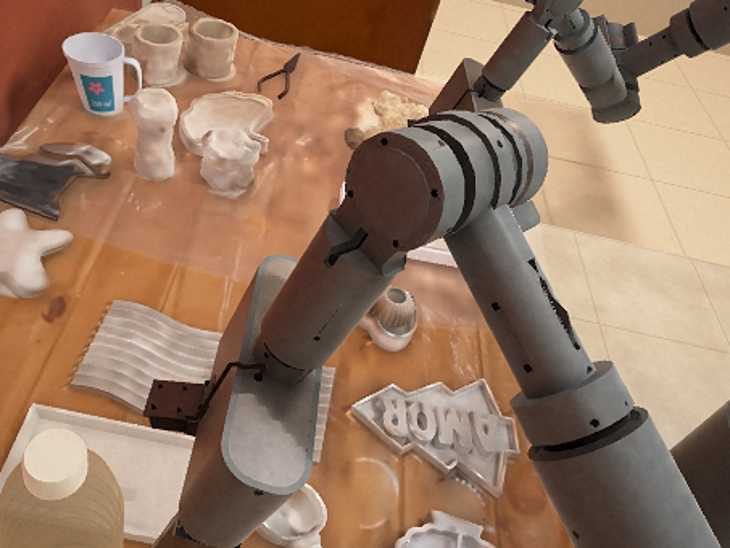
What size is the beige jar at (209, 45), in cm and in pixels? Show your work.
Actual size ≈ 10.0 cm
Opposite edges: (205, 77), (214, 19)
Size in the image = √((214 − 205)² + (77 − 19)²) = 59 px
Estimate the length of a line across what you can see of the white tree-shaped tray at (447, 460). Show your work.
Actual size ≈ 15.2 cm
Opposite edges: (381, 390), (520, 451)
Size in the image = √((520 − 381)² + (451 − 390)²) = 152 px
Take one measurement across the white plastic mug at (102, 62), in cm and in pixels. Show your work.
Actual size ≈ 11.6 cm
Opposite edges: (91, 32), (120, 109)
Size in the image = √((120 − 91)² + (109 − 32)²) = 82 px
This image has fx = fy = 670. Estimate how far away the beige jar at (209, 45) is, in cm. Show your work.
Depth = focal length × actual size ÷ size in the image = 670 × 10.0 ÷ 59 = 113.6 cm
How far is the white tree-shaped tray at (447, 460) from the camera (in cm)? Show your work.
Depth = focal length × actual size ÷ size in the image = 670 × 15.2 ÷ 152 = 67.0 cm
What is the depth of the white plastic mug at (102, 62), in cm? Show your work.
Depth = focal length × actual size ÷ size in the image = 670 × 11.6 ÷ 82 = 94.8 cm
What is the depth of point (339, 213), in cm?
30.4
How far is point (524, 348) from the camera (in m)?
0.286
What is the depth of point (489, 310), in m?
0.294
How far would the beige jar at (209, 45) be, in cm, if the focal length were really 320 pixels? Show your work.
Depth = focal length × actual size ÷ size in the image = 320 × 10.0 ÷ 59 = 54.2 cm
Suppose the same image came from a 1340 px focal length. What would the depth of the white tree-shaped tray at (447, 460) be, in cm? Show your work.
Depth = focal length × actual size ÷ size in the image = 1340 × 15.2 ÷ 152 = 134.0 cm
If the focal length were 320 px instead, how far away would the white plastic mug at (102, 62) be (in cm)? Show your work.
Depth = focal length × actual size ÷ size in the image = 320 × 11.6 ÷ 82 = 45.3 cm
